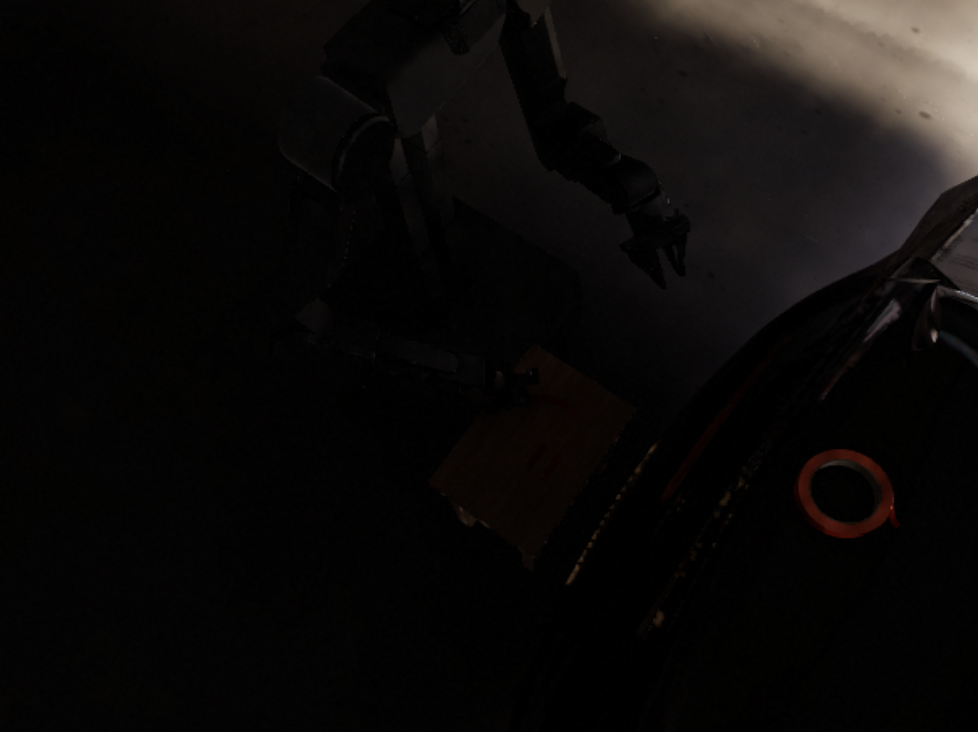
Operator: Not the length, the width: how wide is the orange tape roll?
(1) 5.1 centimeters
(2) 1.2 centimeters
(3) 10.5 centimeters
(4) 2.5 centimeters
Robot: (3) 10.5 centimeters
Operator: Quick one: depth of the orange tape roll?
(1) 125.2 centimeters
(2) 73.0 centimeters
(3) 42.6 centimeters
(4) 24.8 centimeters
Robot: (2) 73.0 centimeters
